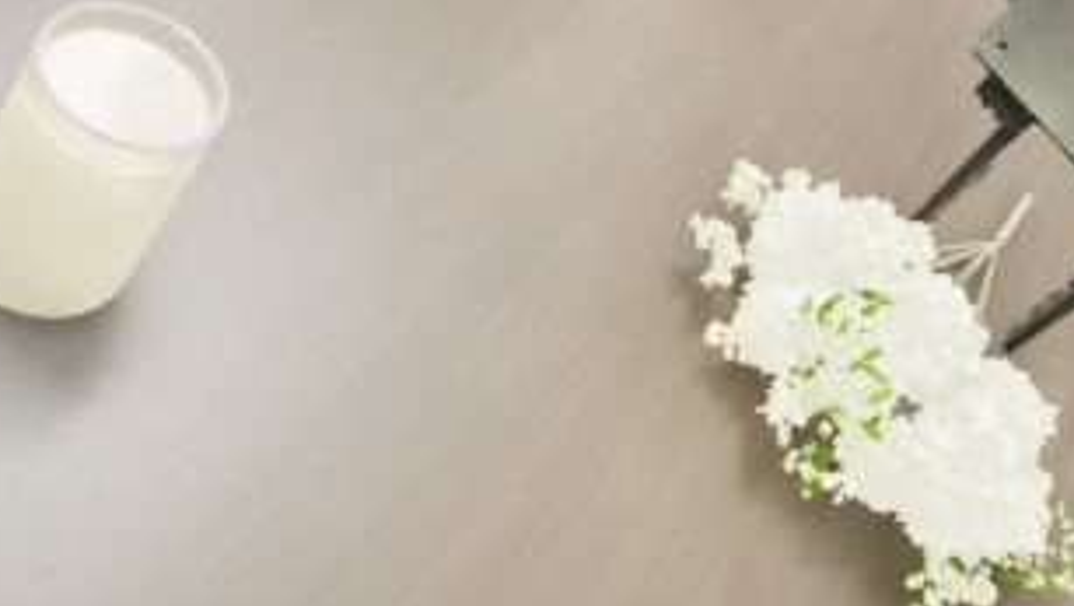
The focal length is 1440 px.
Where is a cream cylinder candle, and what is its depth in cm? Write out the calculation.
Position in the image: (33, 187)
Edges: (14, 311), (160, 18)
Size in the image = √((160 - 14)² + (311 - 18)²) = 327 px
True size ≈ 9.4 cm
Distance from the camera = focal length · true size / size in the image = 1440 · 9.4 / 327 = 41.4 cm
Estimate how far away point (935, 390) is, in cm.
57.0
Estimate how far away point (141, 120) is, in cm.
39.1
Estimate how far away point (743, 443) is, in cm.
56.1
